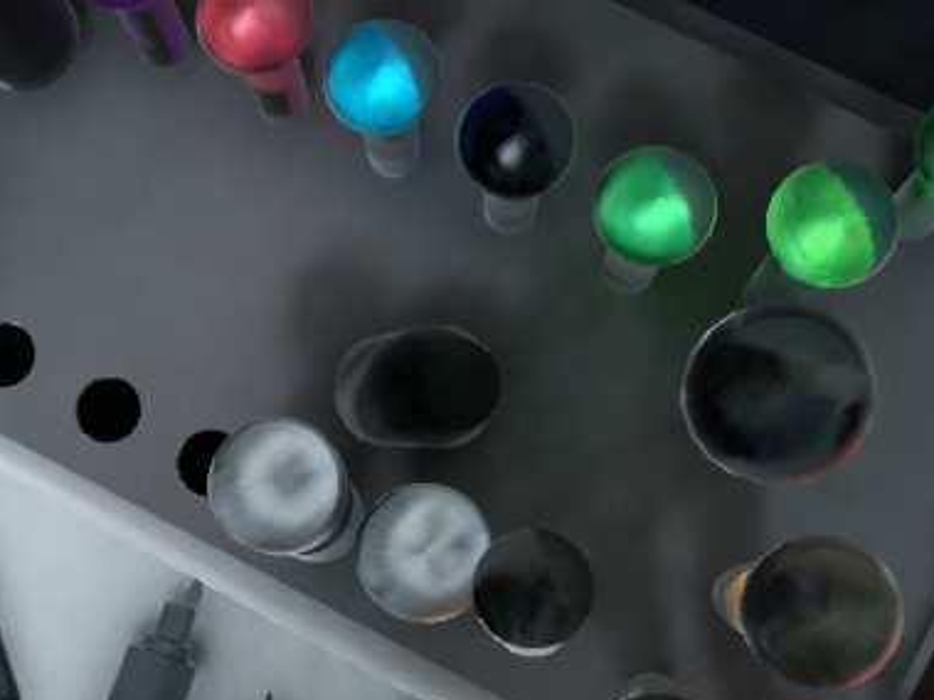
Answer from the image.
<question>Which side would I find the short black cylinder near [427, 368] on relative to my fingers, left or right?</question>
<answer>right</answer>
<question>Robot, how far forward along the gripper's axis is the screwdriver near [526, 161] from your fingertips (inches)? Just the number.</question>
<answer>6.2</answer>
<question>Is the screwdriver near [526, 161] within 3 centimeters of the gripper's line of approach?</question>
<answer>No.</answer>
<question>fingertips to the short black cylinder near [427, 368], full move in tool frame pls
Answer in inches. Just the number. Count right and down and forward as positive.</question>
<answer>(1.0, 0.6, 6.8)</answer>
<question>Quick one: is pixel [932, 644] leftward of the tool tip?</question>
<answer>No.</answer>
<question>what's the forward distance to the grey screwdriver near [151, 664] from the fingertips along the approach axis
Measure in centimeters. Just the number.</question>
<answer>26.3</answer>
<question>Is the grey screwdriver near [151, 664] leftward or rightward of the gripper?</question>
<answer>left</answer>
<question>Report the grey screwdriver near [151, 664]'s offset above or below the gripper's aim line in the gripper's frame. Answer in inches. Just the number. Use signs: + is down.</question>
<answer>3.6</answer>
